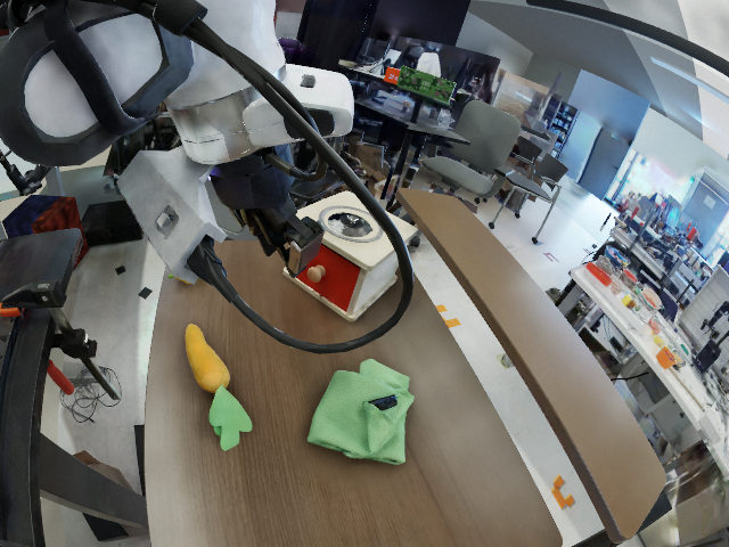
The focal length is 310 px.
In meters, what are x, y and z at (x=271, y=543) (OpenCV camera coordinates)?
(-0.088, 0.254, 0.210)

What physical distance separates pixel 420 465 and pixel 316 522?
5.43 inches

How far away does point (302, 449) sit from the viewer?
29.8 cm

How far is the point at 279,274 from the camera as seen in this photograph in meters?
0.501

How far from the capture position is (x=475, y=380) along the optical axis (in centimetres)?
43.5

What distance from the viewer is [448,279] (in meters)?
1.861

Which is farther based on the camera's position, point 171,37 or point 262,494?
point 262,494

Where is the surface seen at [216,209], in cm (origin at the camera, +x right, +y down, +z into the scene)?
(-46.5, -20.3, 90.2)

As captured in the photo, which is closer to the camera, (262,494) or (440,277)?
(262,494)

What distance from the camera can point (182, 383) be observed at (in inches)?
12.23

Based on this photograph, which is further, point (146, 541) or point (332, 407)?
point (146, 541)

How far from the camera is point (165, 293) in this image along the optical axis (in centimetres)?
39.9

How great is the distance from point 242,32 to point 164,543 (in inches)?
15.83

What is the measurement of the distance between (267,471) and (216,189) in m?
0.273

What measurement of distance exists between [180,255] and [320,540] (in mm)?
284

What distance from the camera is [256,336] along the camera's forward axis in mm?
396

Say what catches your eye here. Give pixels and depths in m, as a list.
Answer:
- orange carrot [209, 367]: 0.303 m
- green towel [358, 425]: 0.313 m
- office chair [472, 179]: 1.867 m
- silver pot lid [357, 227]: 0.448 m
- wooden box [371, 264]: 0.394 m

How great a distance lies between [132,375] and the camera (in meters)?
0.899
